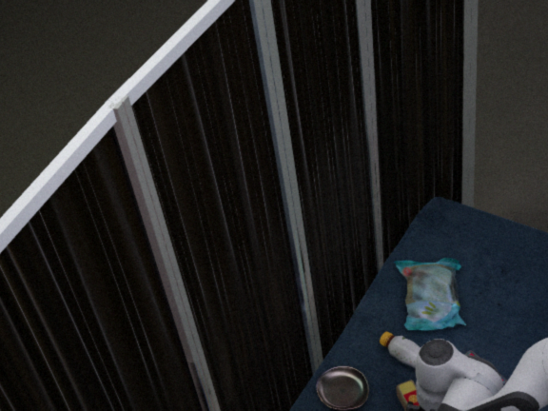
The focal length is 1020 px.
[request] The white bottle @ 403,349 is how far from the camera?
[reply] 2.66 meters
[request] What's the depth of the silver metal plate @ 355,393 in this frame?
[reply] 2.65 meters
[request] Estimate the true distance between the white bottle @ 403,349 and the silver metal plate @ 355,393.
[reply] 0.17 meters
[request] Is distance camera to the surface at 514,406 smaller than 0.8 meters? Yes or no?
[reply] no
